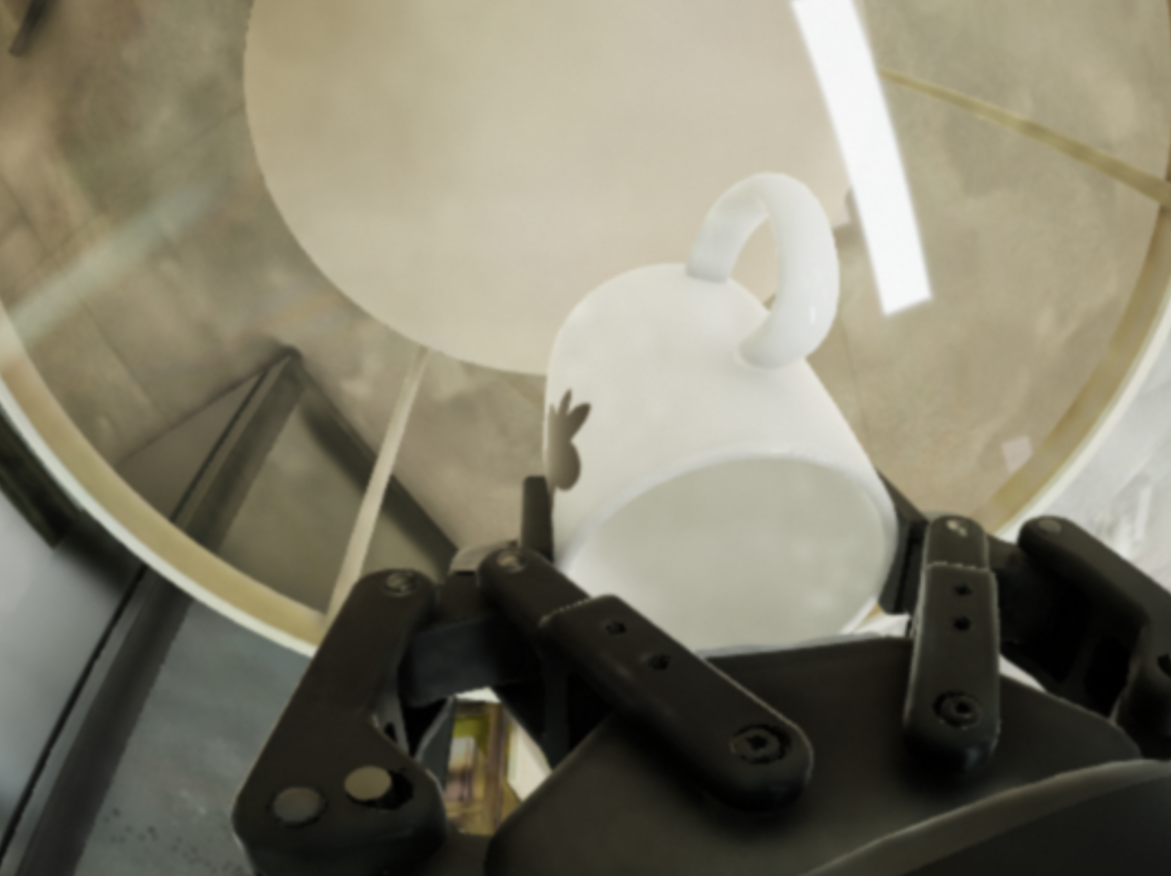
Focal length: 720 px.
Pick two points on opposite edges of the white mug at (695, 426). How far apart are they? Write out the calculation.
Real span: about 6.0 cm
Endpoints: (544, 461), (829, 397)
Span in the image = sqrt((829 - 544)^2 + (461 - 397)^2) = 292 px
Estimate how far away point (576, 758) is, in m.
0.077
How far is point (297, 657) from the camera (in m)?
0.580
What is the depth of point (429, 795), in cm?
6.9
